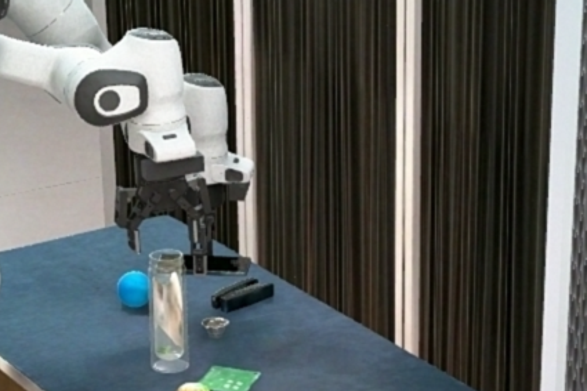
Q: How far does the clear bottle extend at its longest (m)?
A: 0.21 m.
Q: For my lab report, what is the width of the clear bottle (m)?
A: 0.06 m.
